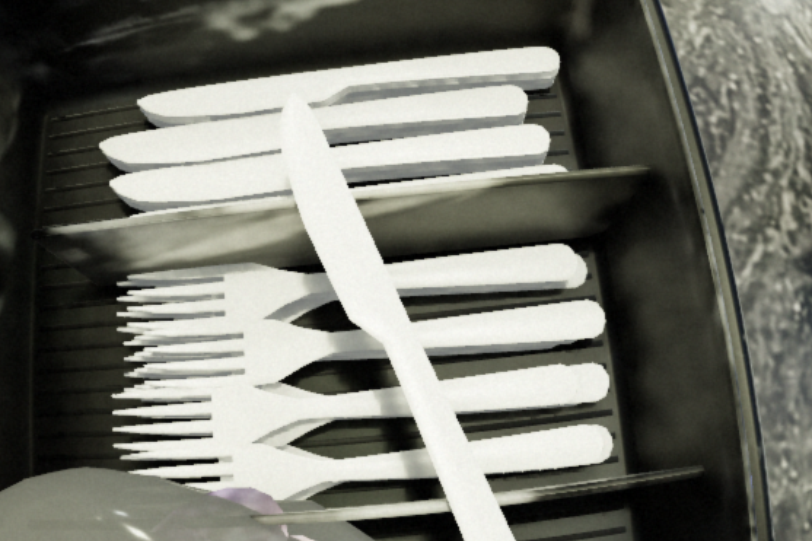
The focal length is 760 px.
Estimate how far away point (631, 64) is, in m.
0.213
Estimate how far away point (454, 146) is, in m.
0.259
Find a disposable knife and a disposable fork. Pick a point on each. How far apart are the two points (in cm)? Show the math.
Disposable knife: at (220, 99), depth ≈ 27.2 cm
Disposable fork: at (248, 470), depth ≈ 23.6 cm
Offset across the image ≈ 12.7 cm
Depth offset = 27.2 - 23.6 = 3.6 cm
Total distance = sqrt(offset across the image^2 + depth offset^2) = sqrt(12.7^2 + 3.6^2) = 13.2 cm
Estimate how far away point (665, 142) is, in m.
0.196
